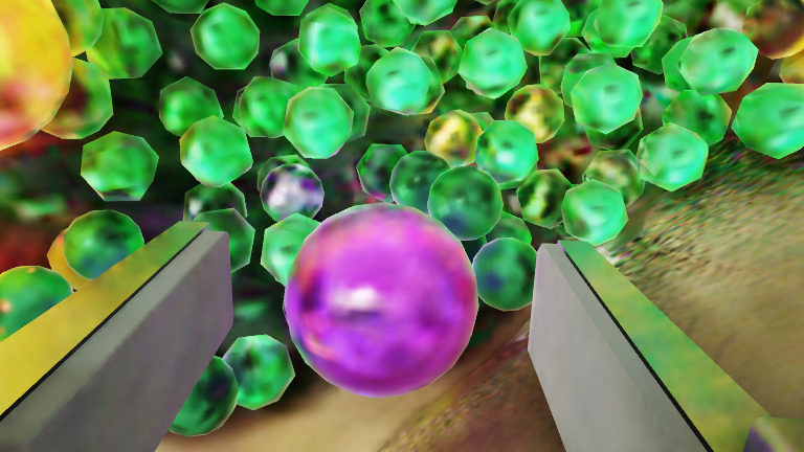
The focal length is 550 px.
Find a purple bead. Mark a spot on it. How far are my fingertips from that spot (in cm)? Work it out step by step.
Where the fingertips would meet: at (381, 285), depth ≈ 7.7 cm
Purple bead: at (412, 323), depth ≈ 7.2 cm
Forward = object depth − fingertip depth = 7.2 − 7.7 = -0.5 cm
Right of the fingertips ≈ 0.4 cm
Down from the fingertips ≈ 0.5 cm
Total distance = √(forward² + right² + down²) = √((-0.5)² + 0.4² + 0.5²) = 0.8 cm
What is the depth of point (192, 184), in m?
0.126
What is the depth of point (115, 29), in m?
0.102
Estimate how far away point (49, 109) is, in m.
0.082
